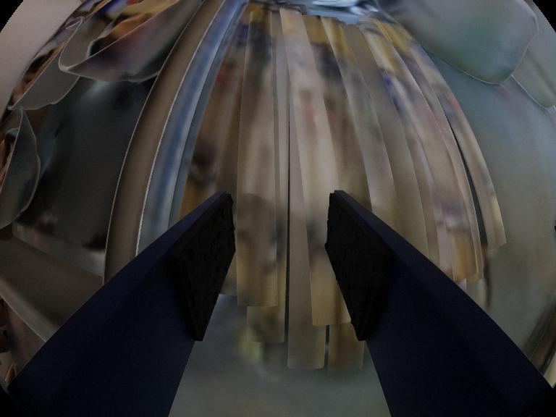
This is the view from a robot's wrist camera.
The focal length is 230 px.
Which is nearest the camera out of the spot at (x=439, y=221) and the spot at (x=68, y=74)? The spot at (x=439, y=221).
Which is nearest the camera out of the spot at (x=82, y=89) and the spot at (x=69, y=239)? The spot at (x=69, y=239).
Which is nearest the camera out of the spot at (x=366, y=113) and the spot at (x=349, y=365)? The spot at (x=349, y=365).
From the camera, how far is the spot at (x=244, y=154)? Around 10.7 cm.
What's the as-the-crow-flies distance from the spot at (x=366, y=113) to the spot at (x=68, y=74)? Around 27.6 cm.
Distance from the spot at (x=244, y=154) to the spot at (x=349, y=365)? Around 11.6 cm.
